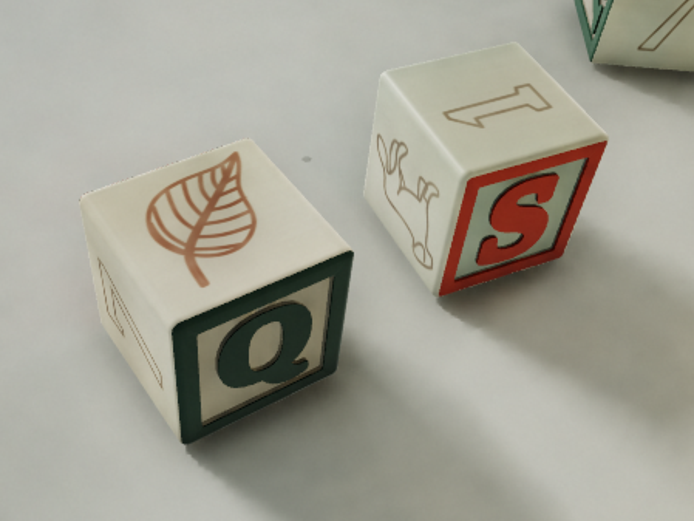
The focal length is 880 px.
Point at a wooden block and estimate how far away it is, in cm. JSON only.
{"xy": [226, 303], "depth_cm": 12.1}
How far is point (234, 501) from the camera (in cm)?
13.7
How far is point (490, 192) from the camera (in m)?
0.149
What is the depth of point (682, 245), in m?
0.181
